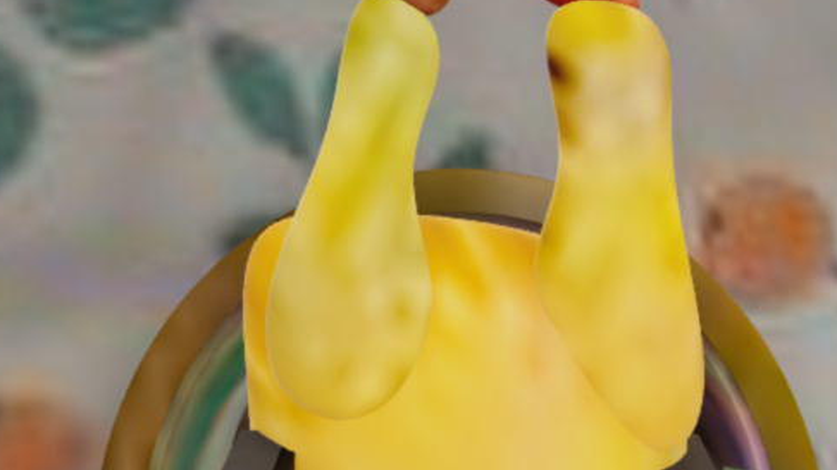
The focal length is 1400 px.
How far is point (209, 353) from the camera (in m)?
0.18
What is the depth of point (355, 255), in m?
0.14
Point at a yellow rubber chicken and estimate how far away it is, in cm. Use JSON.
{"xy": [469, 438], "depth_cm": 13.3}
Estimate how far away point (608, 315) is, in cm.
13.7
